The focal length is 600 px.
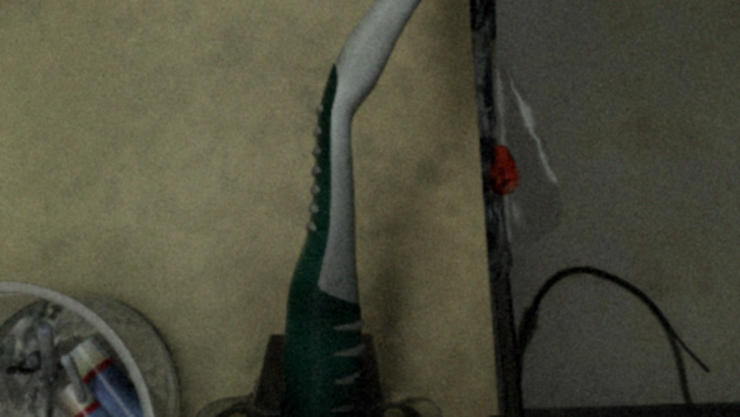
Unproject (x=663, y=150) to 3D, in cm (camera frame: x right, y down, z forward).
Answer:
(56.6, -11.3, 119.9)

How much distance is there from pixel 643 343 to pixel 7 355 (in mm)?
1155

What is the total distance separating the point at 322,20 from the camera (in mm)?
281

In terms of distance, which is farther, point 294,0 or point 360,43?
point 294,0

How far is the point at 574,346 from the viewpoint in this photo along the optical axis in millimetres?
1179

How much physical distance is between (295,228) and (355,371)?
140 mm

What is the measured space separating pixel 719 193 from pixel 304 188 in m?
1.152

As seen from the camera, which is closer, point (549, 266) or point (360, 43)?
point (360, 43)

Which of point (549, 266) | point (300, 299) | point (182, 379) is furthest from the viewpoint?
point (549, 266)

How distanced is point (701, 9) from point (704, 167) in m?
0.315

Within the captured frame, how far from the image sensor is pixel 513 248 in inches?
46.81

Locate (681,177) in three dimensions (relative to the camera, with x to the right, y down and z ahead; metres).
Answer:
(0.597, -0.062, 1.196)

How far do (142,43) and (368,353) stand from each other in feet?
0.666

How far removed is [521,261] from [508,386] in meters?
0.780

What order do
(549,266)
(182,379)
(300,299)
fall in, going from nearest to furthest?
(300,299)
(182,379)
(549,266)

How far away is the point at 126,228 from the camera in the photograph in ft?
0.905

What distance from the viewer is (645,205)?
1.193m

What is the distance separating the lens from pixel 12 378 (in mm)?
253

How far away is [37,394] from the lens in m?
0.249

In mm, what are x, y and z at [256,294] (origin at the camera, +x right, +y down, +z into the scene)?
(-52, 39, 274)

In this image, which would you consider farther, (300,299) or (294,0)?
(294,0)

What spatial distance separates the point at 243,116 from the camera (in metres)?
0.279

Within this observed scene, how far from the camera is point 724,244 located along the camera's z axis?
46.82 inches
